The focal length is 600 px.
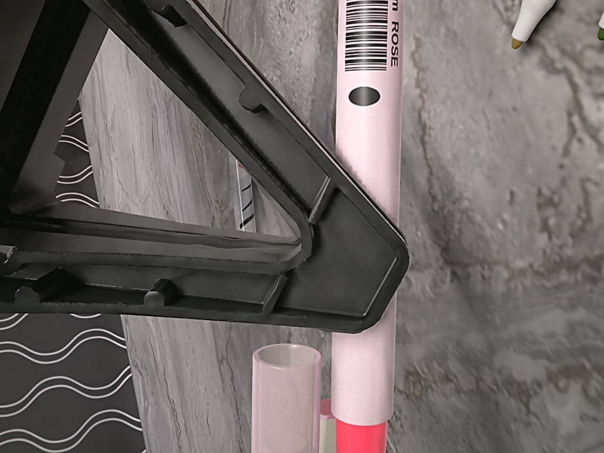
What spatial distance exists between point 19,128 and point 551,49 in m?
0.126

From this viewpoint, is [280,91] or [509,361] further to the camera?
[280,91]

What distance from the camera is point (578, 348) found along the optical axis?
0.492 ft

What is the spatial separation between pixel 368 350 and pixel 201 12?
52mm

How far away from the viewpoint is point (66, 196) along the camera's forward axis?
2.177 feet

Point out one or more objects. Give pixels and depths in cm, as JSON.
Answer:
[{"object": "white pen", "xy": [524, 25], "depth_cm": 15.0}, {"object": "pink translucent pen cap", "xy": [289, 430], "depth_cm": 8.6}]

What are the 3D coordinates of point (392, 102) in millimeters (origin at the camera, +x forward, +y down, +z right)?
(83, -17, 13)

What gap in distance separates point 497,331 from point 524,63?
7.5cm

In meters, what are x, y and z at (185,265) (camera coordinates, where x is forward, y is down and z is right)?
(0.079, 0.005, -0.015)

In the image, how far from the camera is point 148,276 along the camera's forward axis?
0.279 feet

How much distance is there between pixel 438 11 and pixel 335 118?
64mm

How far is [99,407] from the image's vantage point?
56.0cm

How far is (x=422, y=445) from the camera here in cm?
20.3

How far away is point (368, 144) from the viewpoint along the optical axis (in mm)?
83

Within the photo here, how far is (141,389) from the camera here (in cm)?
51.5

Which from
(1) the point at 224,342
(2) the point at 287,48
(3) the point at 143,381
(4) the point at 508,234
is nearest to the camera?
(4) the point at 508,234

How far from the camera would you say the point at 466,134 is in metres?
0.179

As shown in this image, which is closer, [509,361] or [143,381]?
[509,361]
